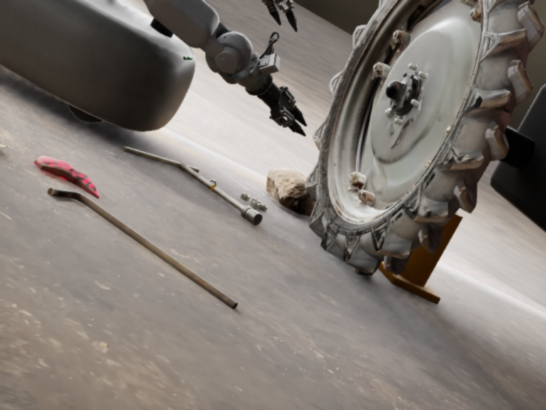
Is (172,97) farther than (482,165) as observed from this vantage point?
Yes

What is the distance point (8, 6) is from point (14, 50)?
101 mm

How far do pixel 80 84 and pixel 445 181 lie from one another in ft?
2.842

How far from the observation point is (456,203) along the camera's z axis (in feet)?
13.288

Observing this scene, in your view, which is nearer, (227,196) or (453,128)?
(453,128)

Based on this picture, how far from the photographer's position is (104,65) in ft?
13.656

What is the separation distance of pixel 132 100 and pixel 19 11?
0.330 m

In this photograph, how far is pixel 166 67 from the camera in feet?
13.955

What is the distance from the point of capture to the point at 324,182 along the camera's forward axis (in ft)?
14.925

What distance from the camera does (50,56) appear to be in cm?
416.4

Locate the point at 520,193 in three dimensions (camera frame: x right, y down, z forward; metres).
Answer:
(0.603, -0.029, 4.430)

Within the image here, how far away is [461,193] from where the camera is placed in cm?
398.9

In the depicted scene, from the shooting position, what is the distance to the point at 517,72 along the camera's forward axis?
3968 mm

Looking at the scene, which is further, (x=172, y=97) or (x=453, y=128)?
(x=172, y=97)

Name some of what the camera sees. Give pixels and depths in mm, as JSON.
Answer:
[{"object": "red black curved wedge", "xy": [55, 165], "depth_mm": 3649}, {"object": "grey tractor wheel", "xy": [502, 19], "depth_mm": 4039}, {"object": "black wheel hub", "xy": [400, 100], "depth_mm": 4331}]

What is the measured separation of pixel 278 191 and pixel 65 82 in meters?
0.733

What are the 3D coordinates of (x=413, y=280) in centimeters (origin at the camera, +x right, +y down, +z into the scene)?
(34.6, 18.5, 447.1)

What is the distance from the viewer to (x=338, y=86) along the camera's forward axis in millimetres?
4679
